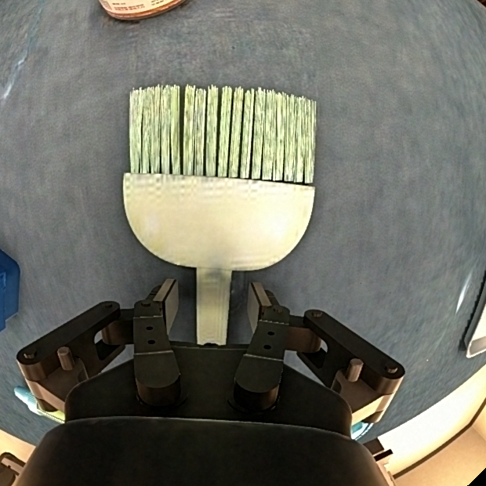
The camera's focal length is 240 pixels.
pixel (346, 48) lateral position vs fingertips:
10.5 cm right
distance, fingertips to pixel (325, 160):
11.9 cm
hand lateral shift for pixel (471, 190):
26.8 cm right
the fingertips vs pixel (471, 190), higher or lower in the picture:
lower
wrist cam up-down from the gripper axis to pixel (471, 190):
8.4 cm up
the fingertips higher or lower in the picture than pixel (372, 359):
higher
